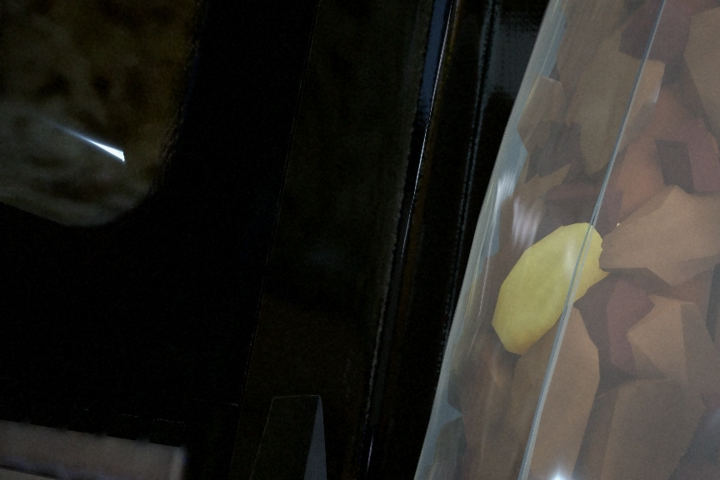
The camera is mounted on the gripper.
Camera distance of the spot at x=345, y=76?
7.9 inches

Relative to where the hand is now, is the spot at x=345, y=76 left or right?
left

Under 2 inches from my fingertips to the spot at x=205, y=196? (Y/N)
N

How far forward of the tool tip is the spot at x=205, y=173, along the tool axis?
2.4 inches

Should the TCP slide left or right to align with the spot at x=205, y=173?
left

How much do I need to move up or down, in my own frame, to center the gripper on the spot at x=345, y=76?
up: 2.0 inches

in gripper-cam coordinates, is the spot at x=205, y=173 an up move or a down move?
up

